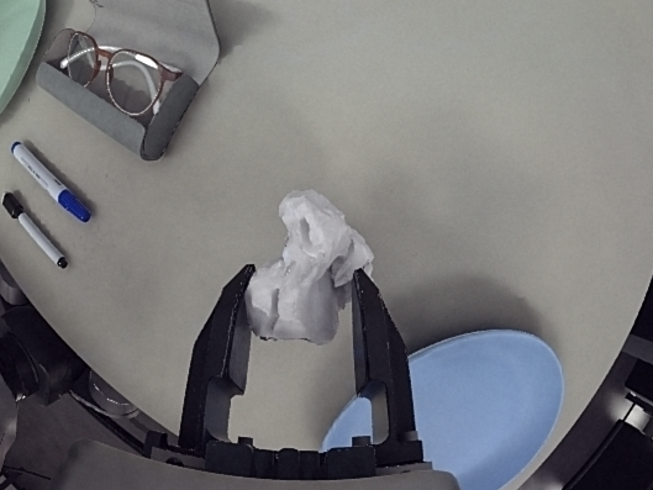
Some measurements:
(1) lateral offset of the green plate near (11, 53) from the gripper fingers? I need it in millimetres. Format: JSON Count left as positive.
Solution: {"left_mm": 337}
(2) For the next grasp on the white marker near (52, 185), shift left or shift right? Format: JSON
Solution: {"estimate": "left"}
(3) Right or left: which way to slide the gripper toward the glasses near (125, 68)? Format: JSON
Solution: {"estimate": "left"}
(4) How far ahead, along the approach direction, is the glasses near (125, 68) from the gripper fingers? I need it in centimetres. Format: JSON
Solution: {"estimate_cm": 10.8}
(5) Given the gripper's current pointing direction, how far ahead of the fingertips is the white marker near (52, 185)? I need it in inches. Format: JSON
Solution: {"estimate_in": 2.4}
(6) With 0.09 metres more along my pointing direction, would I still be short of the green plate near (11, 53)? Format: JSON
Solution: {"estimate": true}
